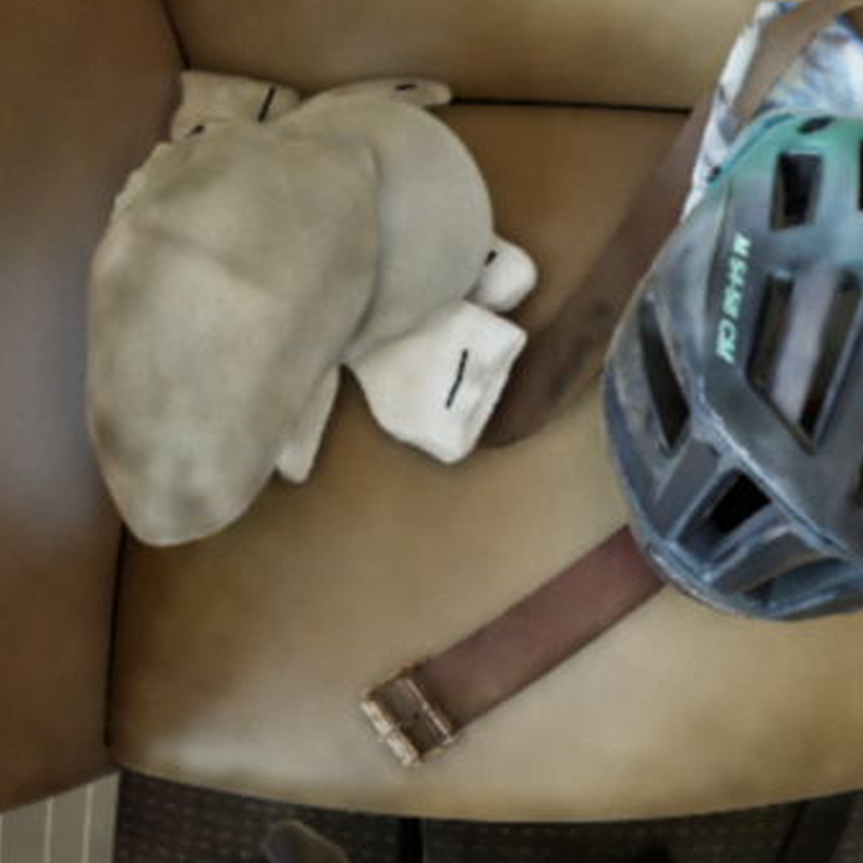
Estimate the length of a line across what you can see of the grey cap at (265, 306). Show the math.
Actual size ~ 12.9 cm
Endpoints: (152, 190), (328, 370)
Size in the image = sqrt((328 - 152)**2 + (370 - 190)**2) = 252 px
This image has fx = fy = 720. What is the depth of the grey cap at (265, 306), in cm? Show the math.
Depth = focal length * actual size / size in the image = 720 * 12.9 / 252 = 36.9 cm
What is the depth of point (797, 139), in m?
0.296
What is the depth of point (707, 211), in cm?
30.3
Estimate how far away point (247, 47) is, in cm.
49.4
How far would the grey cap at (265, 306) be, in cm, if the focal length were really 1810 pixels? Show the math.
Depth = focal length * actual size / size in the image = 1810 * 12.9 / 252 = 92.7 cm
